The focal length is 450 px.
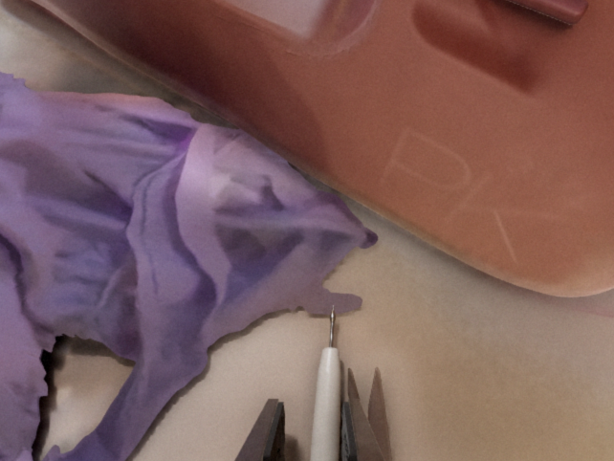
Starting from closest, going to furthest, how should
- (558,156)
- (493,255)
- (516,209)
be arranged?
(558,156)
(516,209)
(493,255)

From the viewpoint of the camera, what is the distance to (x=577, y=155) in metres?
0.137

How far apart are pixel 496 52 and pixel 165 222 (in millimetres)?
154

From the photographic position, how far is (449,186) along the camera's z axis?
17.4 centimetres

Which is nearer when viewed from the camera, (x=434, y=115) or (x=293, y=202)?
(x=434, y=115)

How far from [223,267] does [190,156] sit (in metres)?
0.063

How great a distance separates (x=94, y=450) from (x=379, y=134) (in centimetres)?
16.5

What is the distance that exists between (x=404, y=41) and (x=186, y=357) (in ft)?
0.480

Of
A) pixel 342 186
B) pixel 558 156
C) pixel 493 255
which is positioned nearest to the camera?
pixel 558 156

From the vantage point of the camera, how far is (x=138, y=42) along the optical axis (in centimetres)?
23.7

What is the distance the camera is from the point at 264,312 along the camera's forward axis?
0.658 ft

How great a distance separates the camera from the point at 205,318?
0.650ft

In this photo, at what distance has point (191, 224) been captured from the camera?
21.3 centimetres

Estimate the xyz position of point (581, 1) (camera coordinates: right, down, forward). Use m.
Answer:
(0.067, -0.056, 0.110)

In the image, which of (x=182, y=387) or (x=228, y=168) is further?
(x=228, y=168)

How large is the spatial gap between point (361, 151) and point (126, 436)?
148 mm

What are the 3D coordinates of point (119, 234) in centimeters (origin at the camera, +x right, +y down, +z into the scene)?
(-8.5, 0.2, 21.0)

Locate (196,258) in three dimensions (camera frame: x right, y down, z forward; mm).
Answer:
(-50, 13, 208)

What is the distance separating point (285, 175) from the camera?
0.230 meters

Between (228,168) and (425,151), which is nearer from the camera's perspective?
(425,151)

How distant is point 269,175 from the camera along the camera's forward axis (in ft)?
0.749

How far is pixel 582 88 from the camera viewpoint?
12.4cm

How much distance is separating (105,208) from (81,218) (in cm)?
1.1
